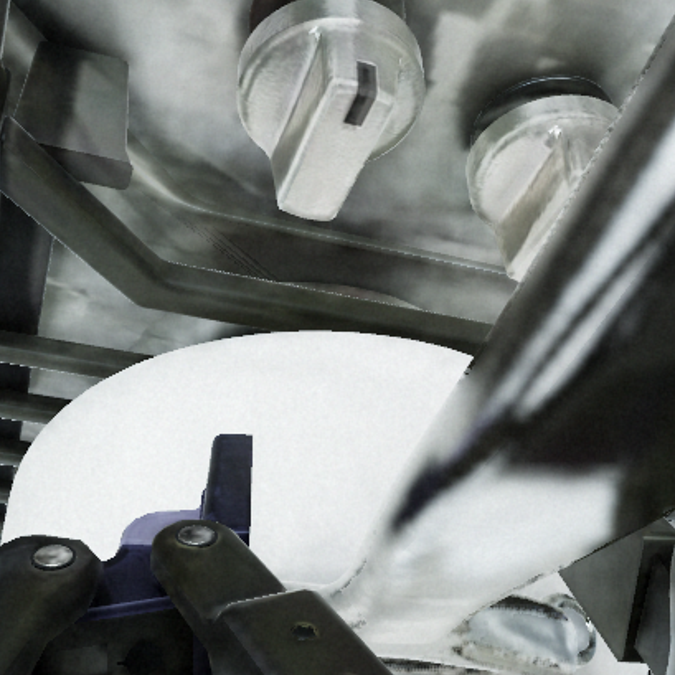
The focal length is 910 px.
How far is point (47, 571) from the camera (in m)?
0.111
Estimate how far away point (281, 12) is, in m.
0.198
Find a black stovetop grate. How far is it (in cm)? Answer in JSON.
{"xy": [60, 141], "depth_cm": 21.3}
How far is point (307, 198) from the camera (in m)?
0.208
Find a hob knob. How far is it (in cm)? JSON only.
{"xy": [329, 99], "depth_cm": 18.4}
